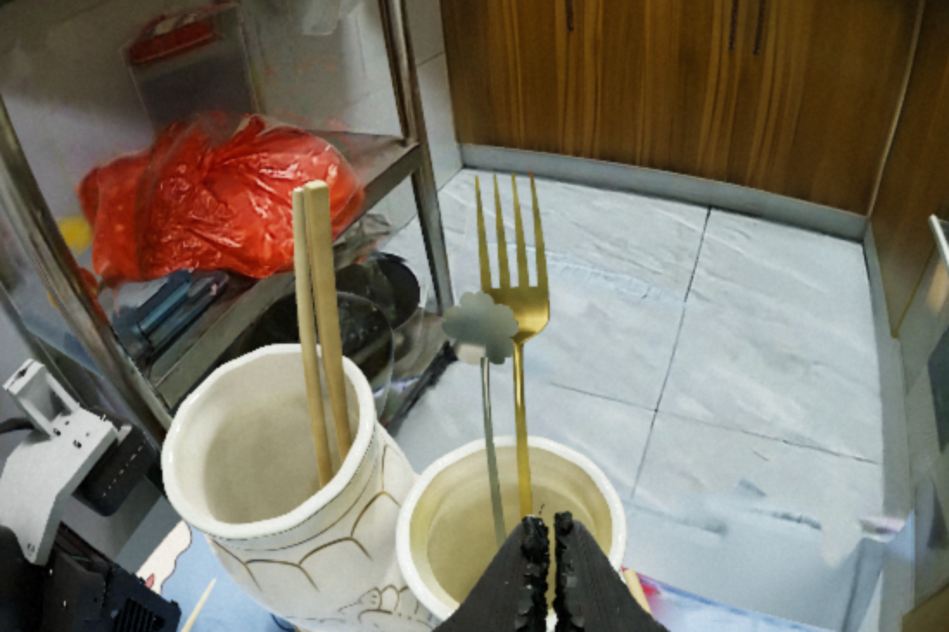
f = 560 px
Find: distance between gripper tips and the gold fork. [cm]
12.7 centimetres

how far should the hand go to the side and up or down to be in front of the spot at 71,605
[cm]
left by 17.7 centimetres, down by 7.7 centimetres

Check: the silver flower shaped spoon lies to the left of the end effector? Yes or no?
yes

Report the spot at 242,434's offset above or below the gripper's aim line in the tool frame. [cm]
down by 5.4 centimetres

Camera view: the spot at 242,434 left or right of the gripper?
left

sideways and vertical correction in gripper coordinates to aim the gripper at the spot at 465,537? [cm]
left by 3.9 centimetres, down by 12.0 centimetres

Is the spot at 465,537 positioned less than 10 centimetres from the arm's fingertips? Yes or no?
no

